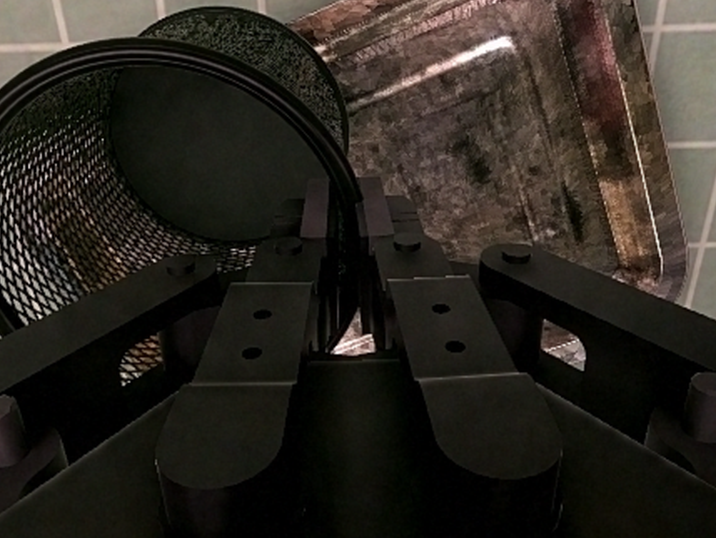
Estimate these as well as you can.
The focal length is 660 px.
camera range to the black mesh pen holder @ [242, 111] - 8.7 inches
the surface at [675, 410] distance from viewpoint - 3.5 inches
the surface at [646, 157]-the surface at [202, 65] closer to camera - the surface at [202, 65]
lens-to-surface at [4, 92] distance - 4.9 inches
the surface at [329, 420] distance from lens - 3.1 inches
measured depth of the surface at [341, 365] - 3.5 inches
